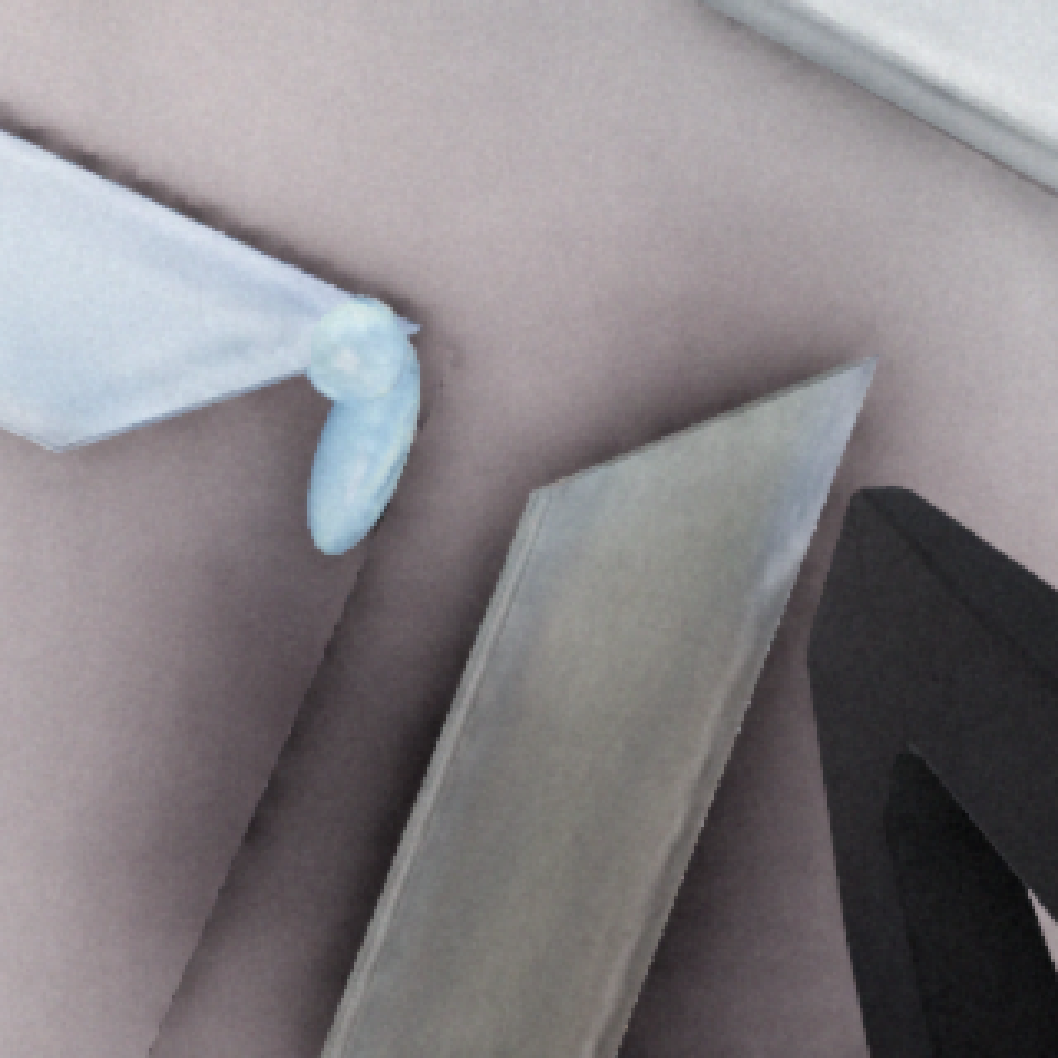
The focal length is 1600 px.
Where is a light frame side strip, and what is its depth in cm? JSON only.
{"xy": [613, 573], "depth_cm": 17.8}
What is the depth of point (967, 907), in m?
0.082
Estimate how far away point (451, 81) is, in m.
0.185
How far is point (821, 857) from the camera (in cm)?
19.3
